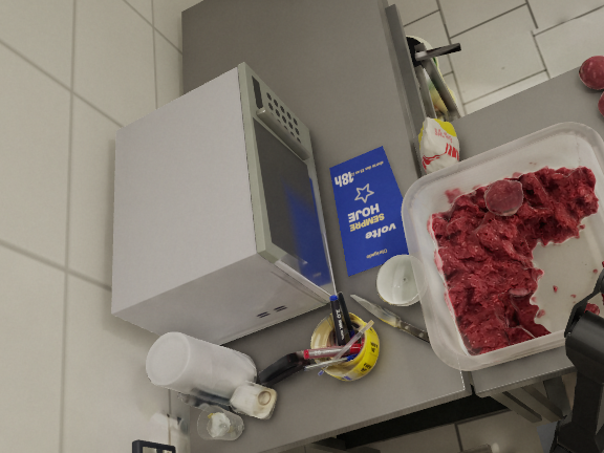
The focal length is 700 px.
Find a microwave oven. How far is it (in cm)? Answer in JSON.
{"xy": [180, 242], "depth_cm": 131.7}
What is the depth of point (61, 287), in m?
1.303
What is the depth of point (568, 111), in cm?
141.3
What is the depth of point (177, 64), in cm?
204.8
